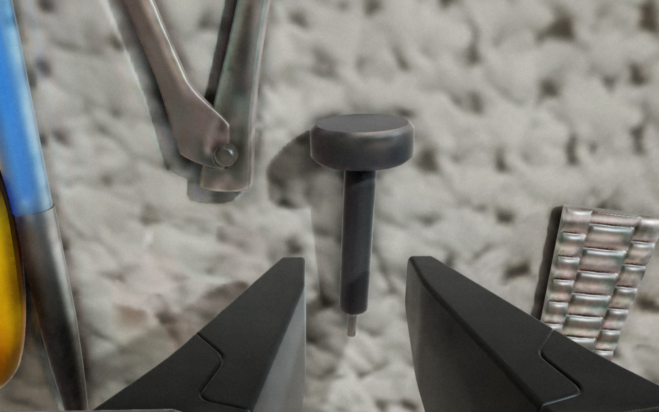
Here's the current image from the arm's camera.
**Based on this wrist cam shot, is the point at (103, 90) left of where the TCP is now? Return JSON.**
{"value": true}

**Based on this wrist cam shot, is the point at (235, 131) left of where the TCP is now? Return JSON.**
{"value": true}

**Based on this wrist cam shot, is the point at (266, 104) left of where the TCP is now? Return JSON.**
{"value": true}

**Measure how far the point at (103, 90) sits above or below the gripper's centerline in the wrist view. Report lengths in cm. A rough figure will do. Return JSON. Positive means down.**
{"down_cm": -3}

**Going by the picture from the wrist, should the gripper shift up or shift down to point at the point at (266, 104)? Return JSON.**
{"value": "up"}

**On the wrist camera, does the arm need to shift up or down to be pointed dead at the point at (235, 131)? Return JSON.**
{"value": "up"}

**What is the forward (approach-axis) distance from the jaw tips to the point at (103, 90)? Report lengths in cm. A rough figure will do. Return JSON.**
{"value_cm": 2}

